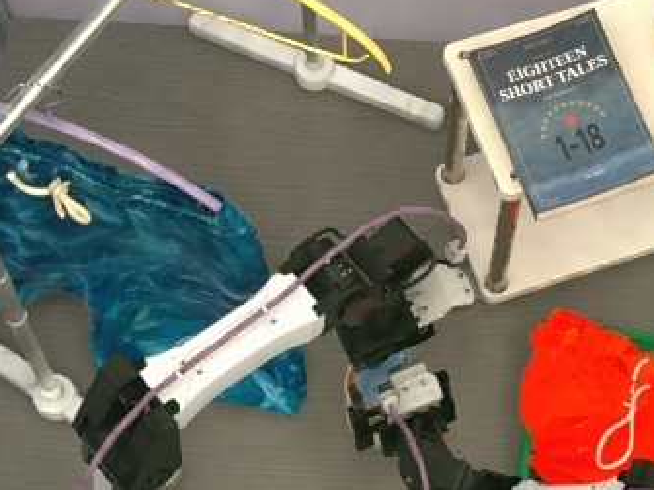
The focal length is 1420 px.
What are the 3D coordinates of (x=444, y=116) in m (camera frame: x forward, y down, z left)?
(1.941, -0.176, -0.160)

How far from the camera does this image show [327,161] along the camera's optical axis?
6.317 ft

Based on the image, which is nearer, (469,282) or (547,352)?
(469,282)

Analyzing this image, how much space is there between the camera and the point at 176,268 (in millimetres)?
1650

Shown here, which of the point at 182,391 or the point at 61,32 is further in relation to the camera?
the point at 61,32

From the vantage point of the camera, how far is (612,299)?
1.82 metres

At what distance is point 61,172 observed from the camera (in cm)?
148.3

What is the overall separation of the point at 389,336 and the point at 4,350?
54.3 centimetres

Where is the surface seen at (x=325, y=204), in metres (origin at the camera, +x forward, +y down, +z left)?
(1.898, -0.055, 0.003)

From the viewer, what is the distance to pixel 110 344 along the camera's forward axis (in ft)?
5.84

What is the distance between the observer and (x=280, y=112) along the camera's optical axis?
6.431 feet

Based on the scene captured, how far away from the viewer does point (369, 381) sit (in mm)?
1694

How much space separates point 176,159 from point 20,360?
346mm

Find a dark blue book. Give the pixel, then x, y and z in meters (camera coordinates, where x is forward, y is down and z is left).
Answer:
[561,155], at (1.499, -0.096, -0.249)

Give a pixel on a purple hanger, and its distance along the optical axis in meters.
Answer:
[79, 131], 1.407 meters

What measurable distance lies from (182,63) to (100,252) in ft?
1.48

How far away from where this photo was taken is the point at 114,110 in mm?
1971

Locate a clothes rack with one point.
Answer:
(49, 391)

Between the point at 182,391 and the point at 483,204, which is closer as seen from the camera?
the point at 182,391

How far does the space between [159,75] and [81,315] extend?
368 mm
